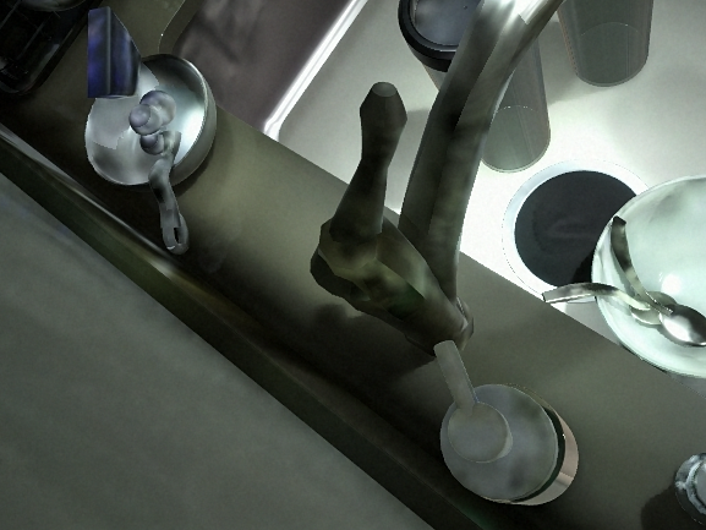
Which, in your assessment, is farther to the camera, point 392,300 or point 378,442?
point 378,442

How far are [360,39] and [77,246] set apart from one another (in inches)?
19.56

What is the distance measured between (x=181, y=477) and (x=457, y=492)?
10.08 inches

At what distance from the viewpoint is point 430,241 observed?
0.430m

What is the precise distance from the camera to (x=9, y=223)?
0.409m

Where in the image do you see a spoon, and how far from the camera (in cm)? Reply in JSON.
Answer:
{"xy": [645, 310], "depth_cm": 65.9}

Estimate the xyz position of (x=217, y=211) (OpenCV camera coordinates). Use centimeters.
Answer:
(-11.2, -4.4, 62.8)

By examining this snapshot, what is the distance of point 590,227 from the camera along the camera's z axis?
72.8cm

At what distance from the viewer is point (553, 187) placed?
0.751 metres

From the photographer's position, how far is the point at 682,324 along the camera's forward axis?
0.650 meters

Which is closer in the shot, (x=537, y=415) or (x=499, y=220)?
(x=537, y=415)

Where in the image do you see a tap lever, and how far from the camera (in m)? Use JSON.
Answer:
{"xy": [379, 132], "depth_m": 0.342}

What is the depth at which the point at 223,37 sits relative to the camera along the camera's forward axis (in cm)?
77.5

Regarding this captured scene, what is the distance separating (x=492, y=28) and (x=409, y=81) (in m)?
0.471

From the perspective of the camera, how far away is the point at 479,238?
0.762 metres

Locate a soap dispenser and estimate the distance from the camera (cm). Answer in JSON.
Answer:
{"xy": [526, 448], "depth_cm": 38.0}

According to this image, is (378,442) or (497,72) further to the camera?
(378,442)

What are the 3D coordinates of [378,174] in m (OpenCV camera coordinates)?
(0.012, -0.042, 0.359)

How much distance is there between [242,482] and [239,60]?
631mm

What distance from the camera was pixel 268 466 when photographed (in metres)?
0.295

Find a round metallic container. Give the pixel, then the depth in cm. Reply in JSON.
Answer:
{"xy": [153, 110], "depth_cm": 58.7}
